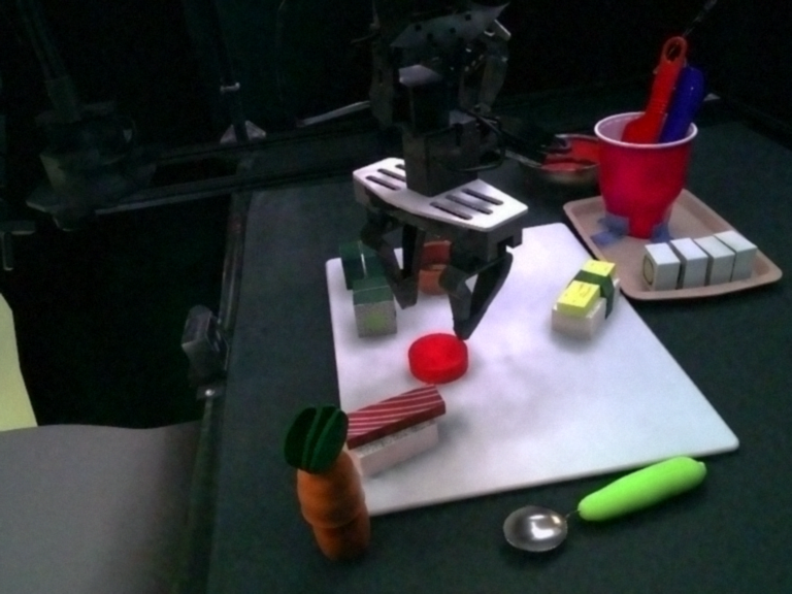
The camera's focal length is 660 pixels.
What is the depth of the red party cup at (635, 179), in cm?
66.0
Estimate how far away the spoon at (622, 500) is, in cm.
43.2
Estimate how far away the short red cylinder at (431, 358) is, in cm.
54.8
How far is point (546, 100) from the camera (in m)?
1.141
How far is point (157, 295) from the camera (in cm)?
130.4
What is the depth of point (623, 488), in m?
0.426
